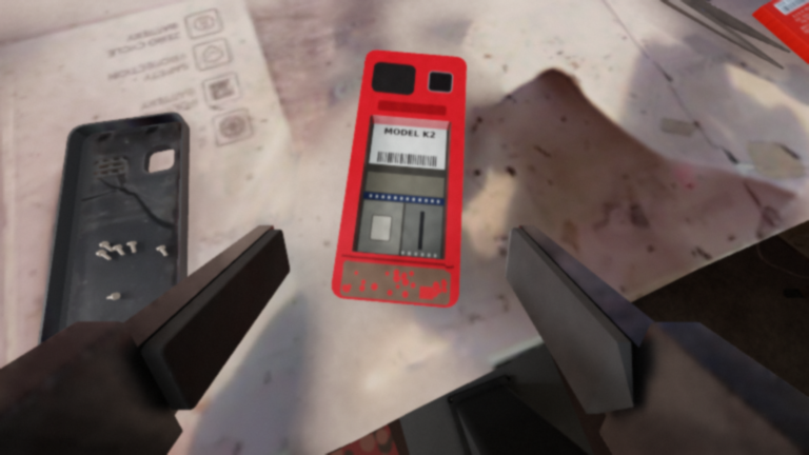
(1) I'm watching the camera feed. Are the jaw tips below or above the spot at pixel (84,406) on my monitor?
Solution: Above.
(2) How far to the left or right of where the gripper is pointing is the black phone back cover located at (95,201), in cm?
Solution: Left 13 centimeters.
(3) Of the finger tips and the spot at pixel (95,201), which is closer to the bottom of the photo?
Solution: The finger tips.
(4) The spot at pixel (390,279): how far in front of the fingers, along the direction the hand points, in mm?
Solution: 13 millimeters.
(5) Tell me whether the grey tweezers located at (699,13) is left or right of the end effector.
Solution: Right.
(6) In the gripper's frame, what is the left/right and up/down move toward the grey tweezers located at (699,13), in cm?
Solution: Right 16 centimeters, up 9 centimeters.
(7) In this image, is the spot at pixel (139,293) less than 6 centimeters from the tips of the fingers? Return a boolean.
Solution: False
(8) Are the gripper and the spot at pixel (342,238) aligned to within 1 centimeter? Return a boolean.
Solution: False
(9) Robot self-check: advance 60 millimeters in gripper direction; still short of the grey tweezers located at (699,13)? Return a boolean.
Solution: True
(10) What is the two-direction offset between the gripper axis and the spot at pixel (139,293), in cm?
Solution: Left 10 centimeters, down 3 centimeters.
